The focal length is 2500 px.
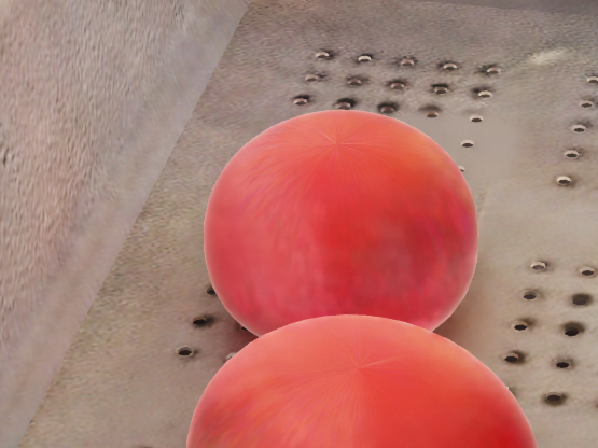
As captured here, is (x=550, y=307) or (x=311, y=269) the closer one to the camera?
(x=311, y=269)

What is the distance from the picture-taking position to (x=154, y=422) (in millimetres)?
593

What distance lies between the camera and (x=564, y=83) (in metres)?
0.704

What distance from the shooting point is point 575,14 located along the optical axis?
2.406 feet

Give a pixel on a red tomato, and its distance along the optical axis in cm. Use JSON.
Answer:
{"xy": [366, 185], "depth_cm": 58.2}

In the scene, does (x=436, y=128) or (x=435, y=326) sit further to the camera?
(x=436, y=128)

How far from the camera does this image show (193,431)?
1.744 ft

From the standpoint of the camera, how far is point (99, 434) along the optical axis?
59.0cm

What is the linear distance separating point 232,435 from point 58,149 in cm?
14.0

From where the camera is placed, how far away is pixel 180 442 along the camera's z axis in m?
0.586

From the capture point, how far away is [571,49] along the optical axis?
2.356 feet

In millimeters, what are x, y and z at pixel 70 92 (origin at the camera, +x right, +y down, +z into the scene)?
(-58, -34, 638)

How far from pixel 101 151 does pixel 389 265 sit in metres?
0.117

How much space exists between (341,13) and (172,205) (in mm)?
106

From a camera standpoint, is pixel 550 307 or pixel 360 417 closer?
pixel 360 417

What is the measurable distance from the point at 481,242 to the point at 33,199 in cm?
11.6

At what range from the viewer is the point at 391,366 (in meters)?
0.518

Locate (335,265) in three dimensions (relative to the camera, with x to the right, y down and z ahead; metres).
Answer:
(0.008, 0.010, 0.576)
